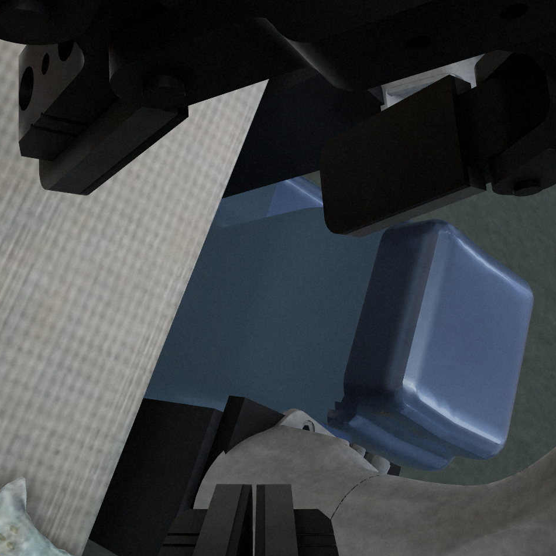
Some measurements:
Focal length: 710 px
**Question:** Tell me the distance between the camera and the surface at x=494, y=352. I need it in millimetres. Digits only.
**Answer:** 793

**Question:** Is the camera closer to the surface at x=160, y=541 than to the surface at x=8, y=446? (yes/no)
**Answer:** No.

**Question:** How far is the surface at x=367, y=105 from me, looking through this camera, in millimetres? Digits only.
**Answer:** 736

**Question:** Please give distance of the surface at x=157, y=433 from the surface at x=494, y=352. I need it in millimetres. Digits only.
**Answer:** 383

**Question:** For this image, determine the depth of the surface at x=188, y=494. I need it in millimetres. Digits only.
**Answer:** 588

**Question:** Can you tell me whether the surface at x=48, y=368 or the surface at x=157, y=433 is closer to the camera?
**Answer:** surface at x=48, y=368

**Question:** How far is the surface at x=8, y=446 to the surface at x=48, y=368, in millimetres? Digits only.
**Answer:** 61

